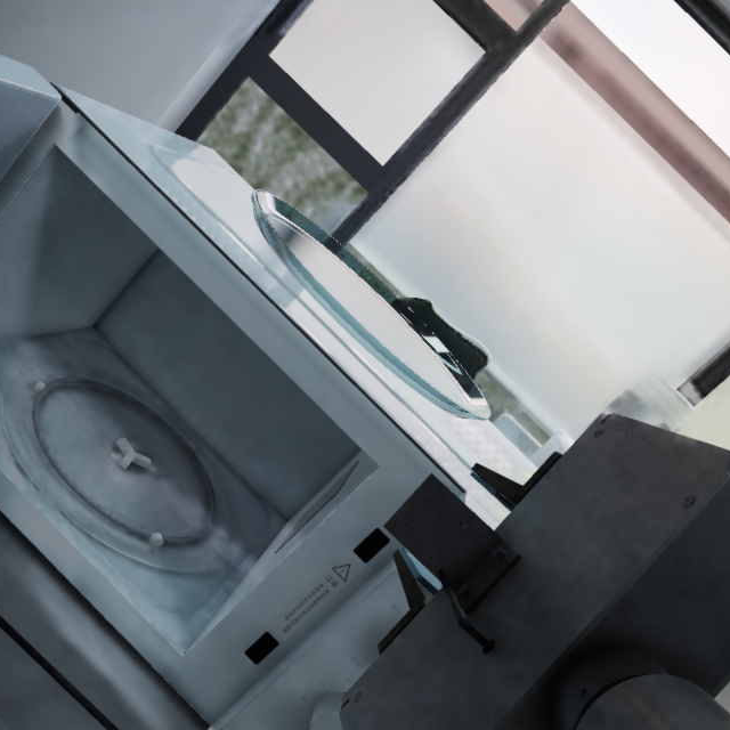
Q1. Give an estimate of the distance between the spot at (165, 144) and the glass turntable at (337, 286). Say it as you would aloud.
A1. One hundred sixty-nine millimetres.

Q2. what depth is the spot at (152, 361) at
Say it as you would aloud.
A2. Seven hundred forty-one millimetres.

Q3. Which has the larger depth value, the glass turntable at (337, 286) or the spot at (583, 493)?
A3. The glass turntable at (337, 286).

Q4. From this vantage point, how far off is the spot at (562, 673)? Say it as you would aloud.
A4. Two hundred two millimetres.

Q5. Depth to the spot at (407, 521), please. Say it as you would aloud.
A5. Two hundred seventy-six millimetres.

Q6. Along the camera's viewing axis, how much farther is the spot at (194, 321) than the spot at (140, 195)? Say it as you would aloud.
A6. Two hundred eighty-one millimetres.

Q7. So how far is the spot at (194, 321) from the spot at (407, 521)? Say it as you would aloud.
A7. Four hundred ninety-eight millimetres.

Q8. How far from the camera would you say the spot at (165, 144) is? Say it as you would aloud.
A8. Five hundred fifty-six millimetres.

